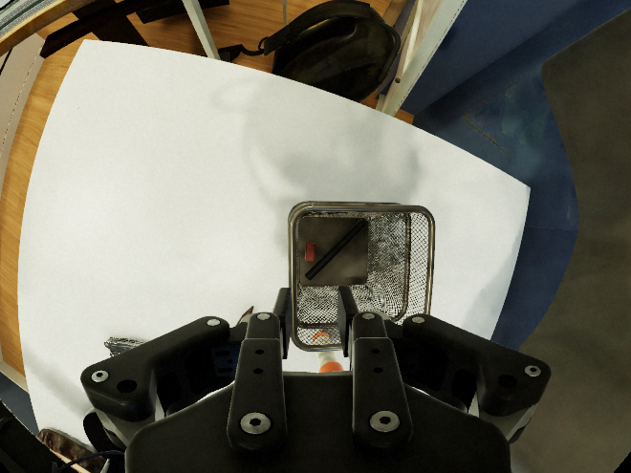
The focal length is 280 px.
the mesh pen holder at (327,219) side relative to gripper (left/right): Right.
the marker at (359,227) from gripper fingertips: 0.137 m.
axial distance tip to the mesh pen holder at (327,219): 0.134 m.
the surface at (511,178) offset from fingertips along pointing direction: 0.204 m.
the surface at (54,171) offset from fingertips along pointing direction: 0.132 m.
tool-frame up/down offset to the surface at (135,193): Up: 0.056 m.
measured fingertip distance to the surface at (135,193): 0.263 m.
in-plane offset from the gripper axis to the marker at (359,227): Right: 0.045 m and up: 0.021 m.
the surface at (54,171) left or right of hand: Left.
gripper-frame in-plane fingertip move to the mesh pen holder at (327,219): Right: 0.014 m and up: 0.029 m.
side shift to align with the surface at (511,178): Right: 0.296 m.
